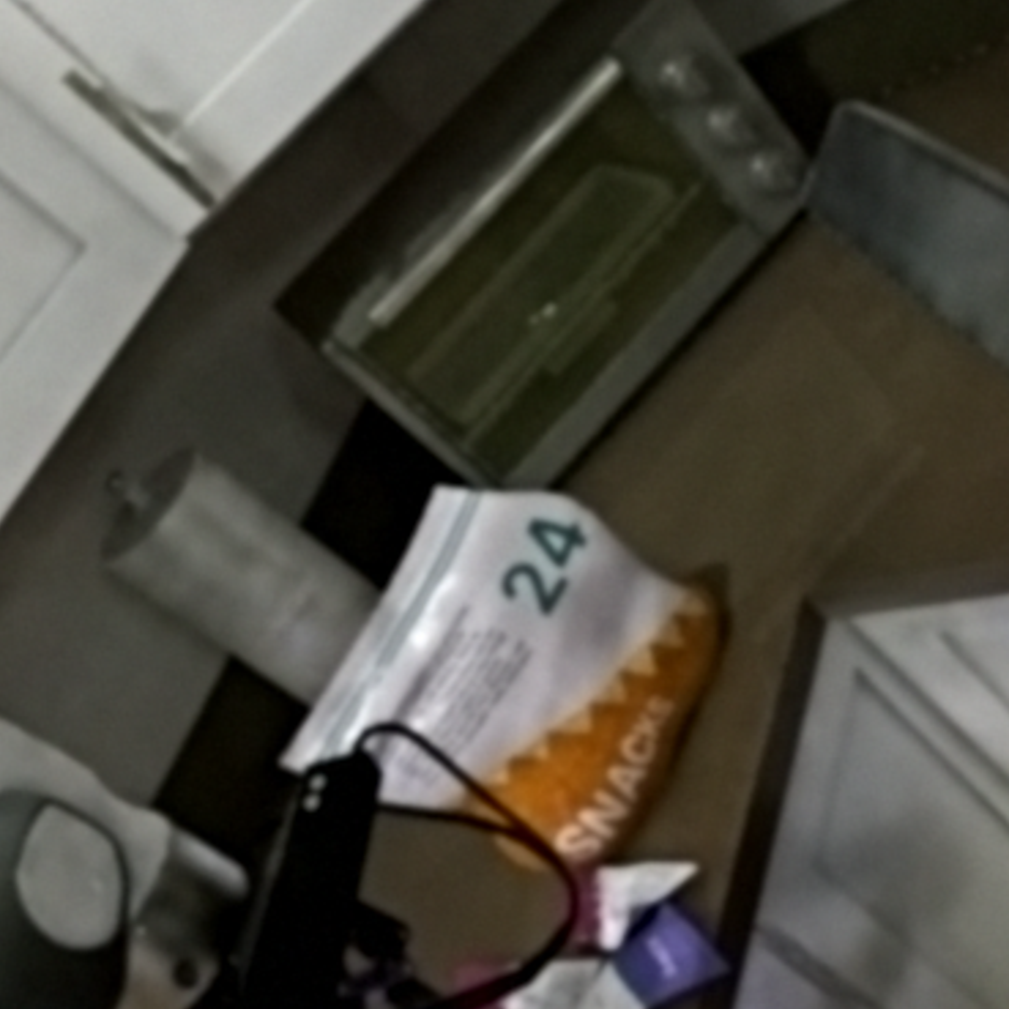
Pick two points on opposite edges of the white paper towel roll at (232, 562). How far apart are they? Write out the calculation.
Physical size ≈ 12.5 cm
Edges: (191, 624), (270, 508)
Apparent size = √((270 - 191)² + (624 - 508)²) = 140 px
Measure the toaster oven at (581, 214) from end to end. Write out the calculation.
Physical size ≈ 47.7 cm
Edges: (390, 415), (732, 57)
Apparent size = √((732 - 390)² + (415 - 57)²) = 495 px
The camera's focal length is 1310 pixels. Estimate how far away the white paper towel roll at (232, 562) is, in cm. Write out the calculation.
Depth = focal length · physical size / apparent size = 1310 · 12.5 / 140 = 117.0 cm
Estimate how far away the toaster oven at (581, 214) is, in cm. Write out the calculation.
Depth = focal length · physical size / apparent size = 1310 · 47.7 / 495 = 126.2 cm
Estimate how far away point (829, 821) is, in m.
1.02
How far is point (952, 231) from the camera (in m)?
0.34
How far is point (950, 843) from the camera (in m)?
1.15
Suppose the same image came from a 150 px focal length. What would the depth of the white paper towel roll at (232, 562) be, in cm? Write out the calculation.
Depth = focal length · physical size / apparent size = 150 · 12.5 / 140 = 13.4 cm
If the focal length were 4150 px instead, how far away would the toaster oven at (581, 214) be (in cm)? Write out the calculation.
Depth = focal length · physical size / apparent size = 4150 · 47.7 / 495 = 399.9 cm
